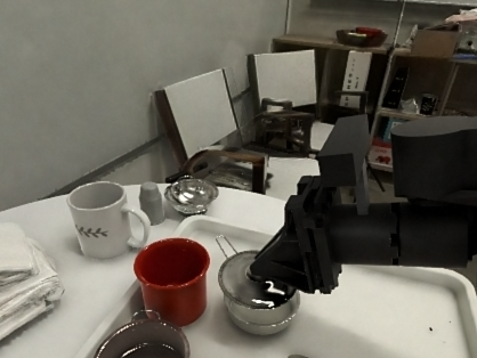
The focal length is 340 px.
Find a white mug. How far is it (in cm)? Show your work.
Pixel: (113, 233)
Edges: (98, 181), (121, 254)
Size in pixels = sqrt((121 - 98)^2 + (254 - 181)^2) = 77 px
Actual size: about 12.1 cm
Distance = focal length * actual size / size in pixels = 340 * 12.1 / 77 = 53.4 cm
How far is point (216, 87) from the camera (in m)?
1.494
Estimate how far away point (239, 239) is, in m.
0.582
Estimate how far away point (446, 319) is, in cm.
46.9
